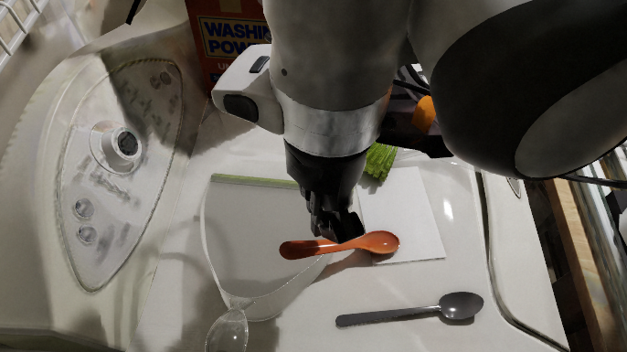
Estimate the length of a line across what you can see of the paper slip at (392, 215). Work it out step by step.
True size ≈ 9.9 cm
Edge pixels: (363, 222), (431, 208)
Apparent size = √((431 - 363)² + (222 - 208)²) = 69 px
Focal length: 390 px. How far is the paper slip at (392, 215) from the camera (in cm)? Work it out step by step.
Depth = focal length · true size / apparent size = 390 · 9.9 / 69 = 56.0 cm
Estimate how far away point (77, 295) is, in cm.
39.8
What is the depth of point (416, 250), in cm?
51.6
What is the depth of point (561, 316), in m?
0.871
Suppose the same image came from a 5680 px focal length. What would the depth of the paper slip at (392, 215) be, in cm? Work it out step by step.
Depth = focal length · true size / apparent size = 5680 · 9.9 / 69 = 815.0 cm
